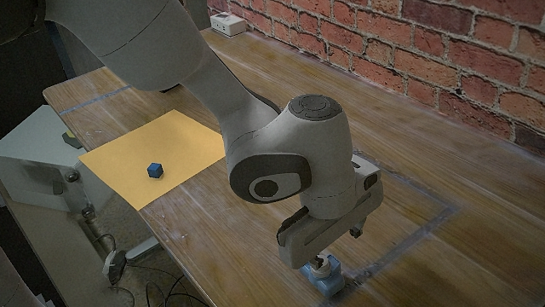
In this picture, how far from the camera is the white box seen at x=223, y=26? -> 5.9 ft from the camera.
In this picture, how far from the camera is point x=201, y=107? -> 4.6 ft from the camera.
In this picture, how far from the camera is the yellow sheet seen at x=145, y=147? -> 4.2 ft from the camera.
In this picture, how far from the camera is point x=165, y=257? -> 7.0 ft from the camera.
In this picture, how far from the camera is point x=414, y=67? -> 4.1 ft from the camera.
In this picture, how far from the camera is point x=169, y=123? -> 4.4 ft from the camera.
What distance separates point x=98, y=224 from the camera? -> About 7.7 ft.
